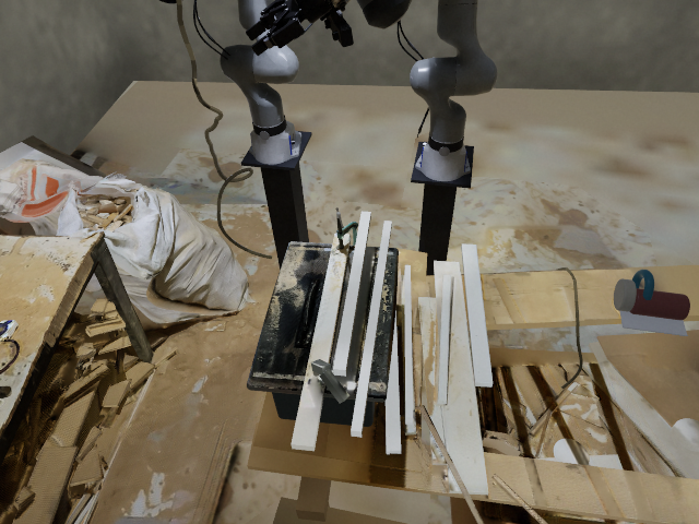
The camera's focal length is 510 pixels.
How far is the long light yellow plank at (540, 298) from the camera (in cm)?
163.0
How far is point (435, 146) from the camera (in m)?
1.659
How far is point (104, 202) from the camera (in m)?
2.140
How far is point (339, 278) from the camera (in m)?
1.412
